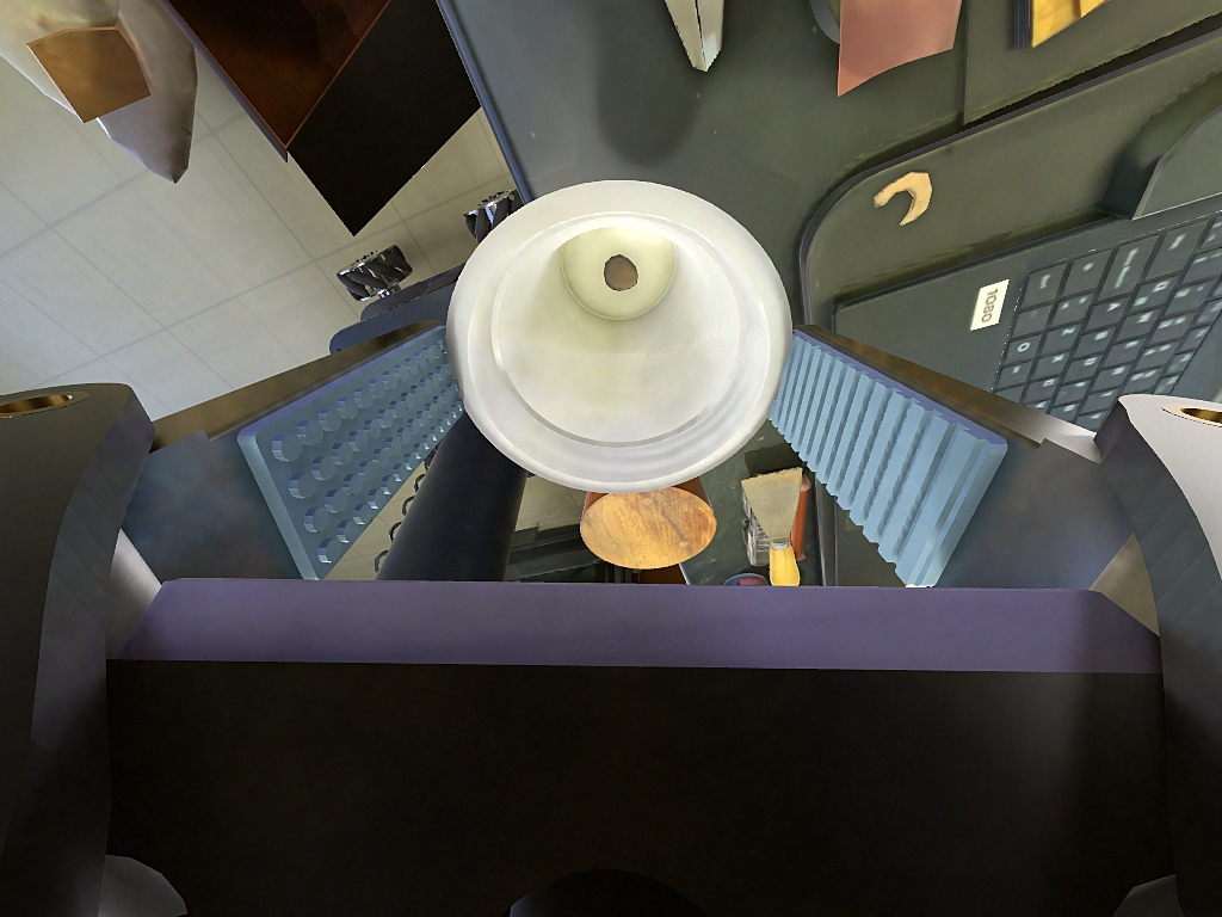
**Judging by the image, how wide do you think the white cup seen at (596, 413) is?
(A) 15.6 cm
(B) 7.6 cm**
B

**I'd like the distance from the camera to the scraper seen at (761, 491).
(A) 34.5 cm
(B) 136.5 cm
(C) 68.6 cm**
A

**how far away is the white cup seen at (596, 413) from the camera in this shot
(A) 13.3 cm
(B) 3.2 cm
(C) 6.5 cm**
A

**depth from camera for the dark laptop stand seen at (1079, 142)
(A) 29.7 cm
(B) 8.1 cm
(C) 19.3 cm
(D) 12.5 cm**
C

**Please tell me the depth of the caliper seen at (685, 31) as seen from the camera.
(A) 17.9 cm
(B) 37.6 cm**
A

